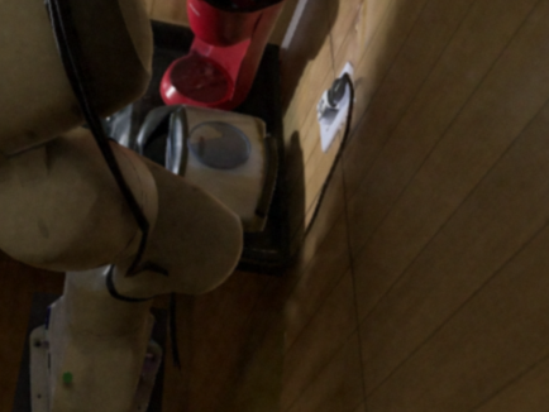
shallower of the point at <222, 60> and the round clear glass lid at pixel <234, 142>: The round clear glass lid at pixel <234, 142>.
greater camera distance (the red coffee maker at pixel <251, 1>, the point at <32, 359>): The red coffee maker at pixel <251, 1>.
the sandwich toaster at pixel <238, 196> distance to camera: 116 cm.
